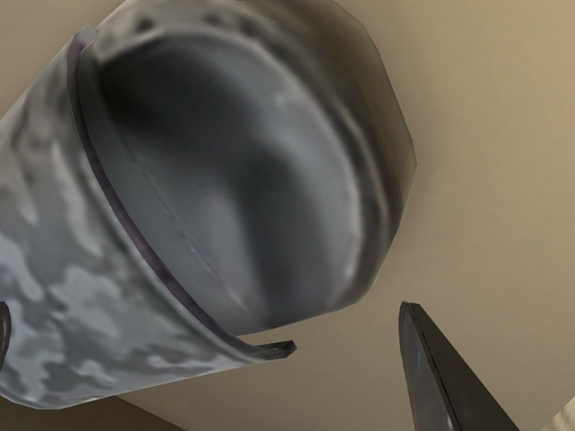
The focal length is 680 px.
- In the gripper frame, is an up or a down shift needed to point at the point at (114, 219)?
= down
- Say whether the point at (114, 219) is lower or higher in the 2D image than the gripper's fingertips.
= higher
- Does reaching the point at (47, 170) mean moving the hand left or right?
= left
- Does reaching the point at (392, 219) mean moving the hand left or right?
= right
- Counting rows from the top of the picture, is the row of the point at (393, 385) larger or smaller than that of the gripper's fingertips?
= larger
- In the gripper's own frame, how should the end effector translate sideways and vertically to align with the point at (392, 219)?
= 4.2 cm to the right and 3.4 cm down
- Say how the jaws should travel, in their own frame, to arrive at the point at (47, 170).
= 4.5 cm to the left, 1.9 cm down and 7.0 cm forward
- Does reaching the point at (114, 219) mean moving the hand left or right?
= left
